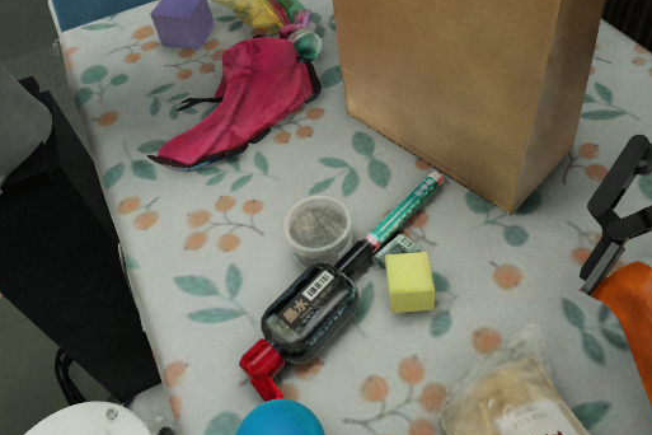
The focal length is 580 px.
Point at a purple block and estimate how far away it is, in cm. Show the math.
Pixel: (179, 26)
Edge pixels: (151, 17), (213, 22)
Apparent span = sqrt((213 - 151)^2 + (22 - 17)^2) = 62 px
Actual span: about 7.7 cm
Depth = focal length * actual span / apparent span = 580 * 7.7 / 62 = 72.0 cm
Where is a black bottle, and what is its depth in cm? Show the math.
Pixel: (317, 314)
Edge pixels: (274, 348), (346, 276)
Apparent span = sqrt((346 - 274)^2 + (348 - 276)^2) = 102 px
Actual span: about 7.9 cm
Depth = focal length * actual span / apparent span = 580 * 7.9 / 102 = 44.9 cm
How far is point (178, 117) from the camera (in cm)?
65.7
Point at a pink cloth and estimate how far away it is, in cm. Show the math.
Pixel: (280, 75)
Edge pixels: (155, 162), (297, 54)
Apparent span = sqrt((297 - 155)^2 + (162 - 54)^2) = 178 px
Actual span: about 19.7 cm
Depth = focal length * actual span / apparent span = 580 * 19.7 / 178 = 64.2 cm
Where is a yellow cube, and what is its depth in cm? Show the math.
Pixel: (403, 293)
Edge pixels: (407, 253), (413, 311)
Apparent span = sqrt((413 - 407)^2 + (311 - 253)^2) = 58 px
Actual span: about 4.7 cm
Depth = focal length * actual span / apparent span = 580 * 4.7 / 58 = 47.0 cm
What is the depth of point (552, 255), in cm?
50.4
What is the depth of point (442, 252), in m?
0.515
